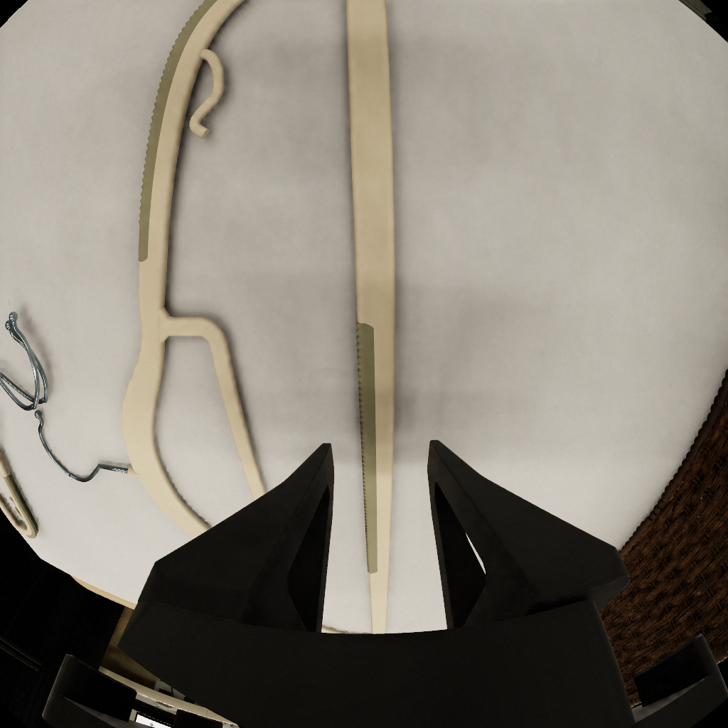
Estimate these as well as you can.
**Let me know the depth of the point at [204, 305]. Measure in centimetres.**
around 10.8 cm

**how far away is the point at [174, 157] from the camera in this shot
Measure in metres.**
around 0.082 m

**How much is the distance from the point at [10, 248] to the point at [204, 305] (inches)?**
around 4.7 in

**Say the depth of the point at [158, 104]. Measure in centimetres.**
around 7.2 cm

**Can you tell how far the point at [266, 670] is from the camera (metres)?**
around 0.030 m

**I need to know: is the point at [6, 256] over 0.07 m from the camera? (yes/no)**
yes

